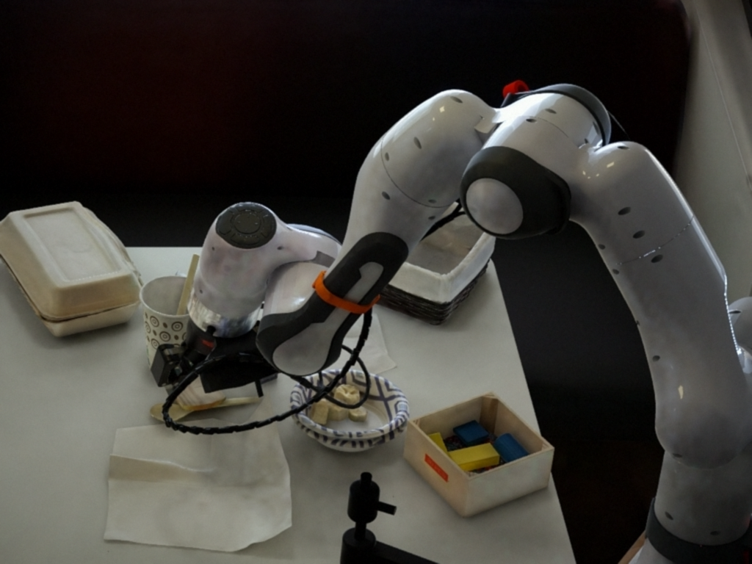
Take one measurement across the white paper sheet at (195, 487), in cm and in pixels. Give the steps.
Real size: about 22.2 cm
Edge pixels: (108, 489), (289, 485)
Apparent size = sqrt((289 - 108)^2 + (489 - 485)^2) = 181 px
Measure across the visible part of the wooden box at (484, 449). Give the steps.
Real size: about 15.4 cm
Edge pixels: (420, 475), (535, 430)
Apparent size = sqrt((535 - 420)^2 + (475 - 430)^2) = 123 px
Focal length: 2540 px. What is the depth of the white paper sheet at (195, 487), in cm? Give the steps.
Depth = focal length * real size / apparent size = 2540 * 22.2 / 181 = 311.5 cm
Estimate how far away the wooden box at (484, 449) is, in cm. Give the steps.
Depth = focal length * real size / apparent size = 2540 * 15.4 / 123 = 318.0 cm
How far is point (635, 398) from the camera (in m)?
3.800
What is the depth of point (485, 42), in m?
3.999
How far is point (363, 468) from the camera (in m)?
3.186
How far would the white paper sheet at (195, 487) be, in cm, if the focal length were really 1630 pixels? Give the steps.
Depth = focal length * real size / apparent size = 1630 * 22.2 / 181 = 199.9 cm
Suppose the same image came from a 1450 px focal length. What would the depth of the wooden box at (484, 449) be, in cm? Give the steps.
Depth = focal length * real size / apparent size = 1450 * 15.4 / 123 = 181.5 cm
